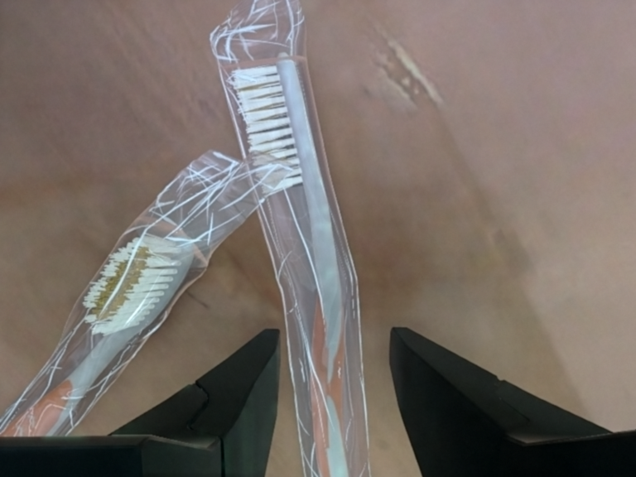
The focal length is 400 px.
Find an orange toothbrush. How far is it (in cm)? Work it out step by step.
Pixel: (105, 311)
Edge pixels: (104, 262), (167, 315)
Size in pixels = √((167 − 104)² + (315 − 262)²) = 82 px
Actual size ≈ 2.1 cm
Depth = focal length × actual size ÷ size in pixels = 400 × 2.1 ÷ 82 = 10.2 cm
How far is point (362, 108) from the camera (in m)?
0.105
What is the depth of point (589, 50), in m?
0.102
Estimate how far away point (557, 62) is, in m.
0.103
